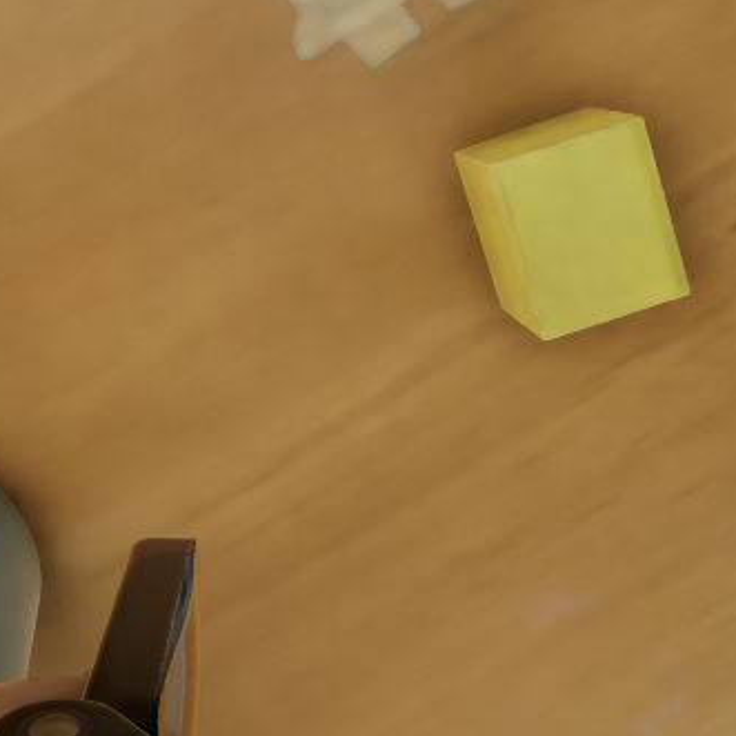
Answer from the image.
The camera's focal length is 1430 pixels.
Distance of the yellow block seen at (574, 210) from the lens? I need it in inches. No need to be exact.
10 inches
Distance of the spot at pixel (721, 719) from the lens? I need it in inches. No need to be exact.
12 inches
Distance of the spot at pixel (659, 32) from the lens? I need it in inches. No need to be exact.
11 inches
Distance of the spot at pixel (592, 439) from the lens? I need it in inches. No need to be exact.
12 inches
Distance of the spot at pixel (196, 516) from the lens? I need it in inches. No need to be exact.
12 inches
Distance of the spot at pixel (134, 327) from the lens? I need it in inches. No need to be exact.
11 inches
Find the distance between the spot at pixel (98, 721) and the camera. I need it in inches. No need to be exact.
4 inches
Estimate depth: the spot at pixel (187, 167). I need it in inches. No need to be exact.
11 inches
